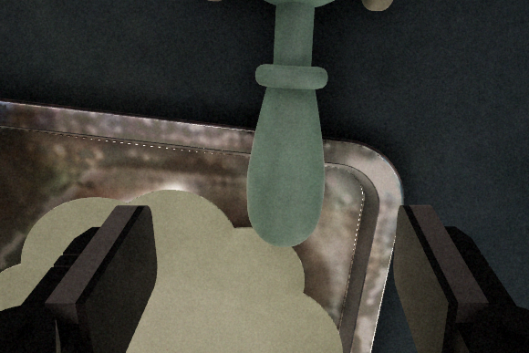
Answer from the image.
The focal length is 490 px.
How long is a straight line from the fingertips to the spot at pixel (0,72), in centimetres?
16 centimeters
left or right of the jaws: the spot at pixel (13,130)
left
How far does the hand have to reach forward to get level with the spot at pixel (13,130), in centimetres?
10 centimeters
